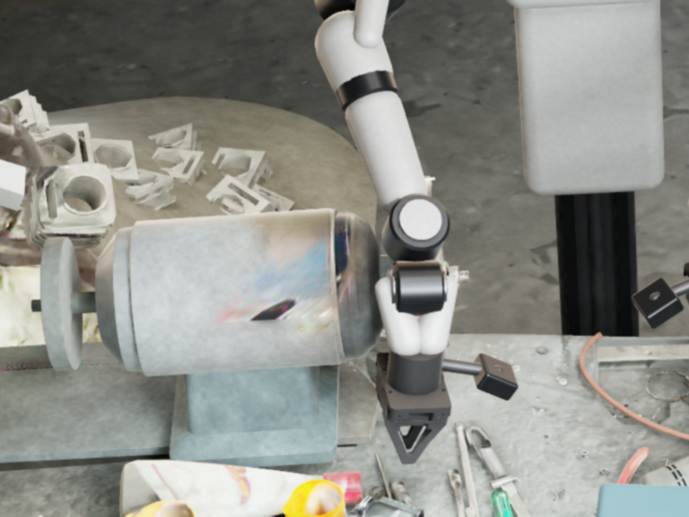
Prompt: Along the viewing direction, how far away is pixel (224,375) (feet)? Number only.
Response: 10.2

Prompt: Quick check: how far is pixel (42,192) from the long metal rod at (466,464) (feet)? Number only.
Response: 4.8

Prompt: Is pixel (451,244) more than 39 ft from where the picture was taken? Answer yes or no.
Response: No

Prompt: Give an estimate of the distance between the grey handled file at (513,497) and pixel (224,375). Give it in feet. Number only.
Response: 1.2

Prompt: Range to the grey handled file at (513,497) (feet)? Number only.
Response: 10.1

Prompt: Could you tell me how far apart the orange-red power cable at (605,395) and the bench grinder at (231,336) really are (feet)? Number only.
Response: 1.5

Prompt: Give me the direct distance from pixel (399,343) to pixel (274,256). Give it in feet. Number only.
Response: 0.7

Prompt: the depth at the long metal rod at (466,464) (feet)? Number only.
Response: 10.2

